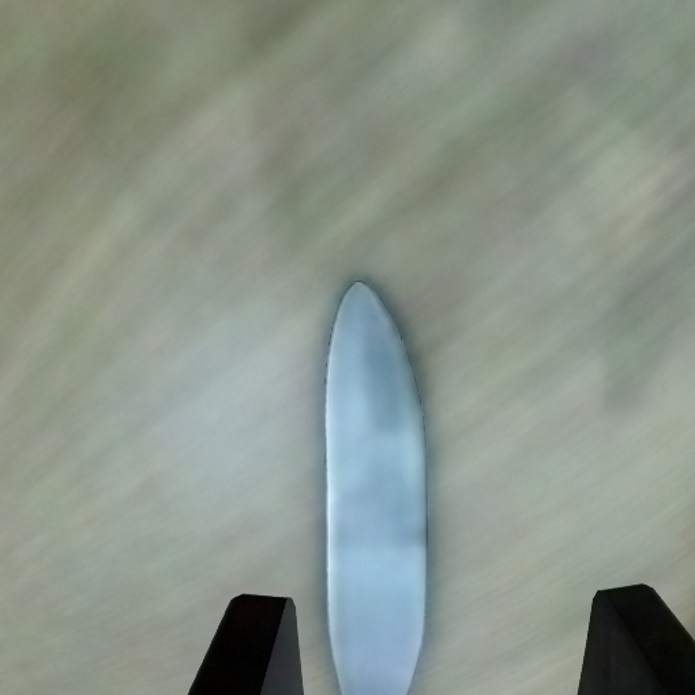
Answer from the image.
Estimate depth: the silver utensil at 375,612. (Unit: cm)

It's 11.7 cm away.

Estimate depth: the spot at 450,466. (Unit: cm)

It's 10.8 cm away.

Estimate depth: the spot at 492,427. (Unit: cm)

It's 10.5 cm away.

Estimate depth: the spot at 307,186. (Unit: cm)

It's 9.5 cm away.

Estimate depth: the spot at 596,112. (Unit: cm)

It's 8.7 cm away.

